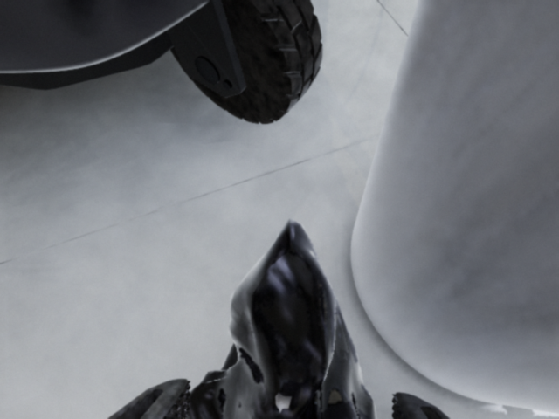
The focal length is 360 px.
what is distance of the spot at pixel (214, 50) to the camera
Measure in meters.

~0.258 meters

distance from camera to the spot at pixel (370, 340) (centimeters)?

~25.3 centimeters

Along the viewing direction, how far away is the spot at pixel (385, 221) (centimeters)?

~16.4 centimeters

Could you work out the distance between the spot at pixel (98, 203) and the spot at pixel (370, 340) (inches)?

~9.8 inches

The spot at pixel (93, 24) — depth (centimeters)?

~14.2 centimeters

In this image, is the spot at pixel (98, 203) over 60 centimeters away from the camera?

no

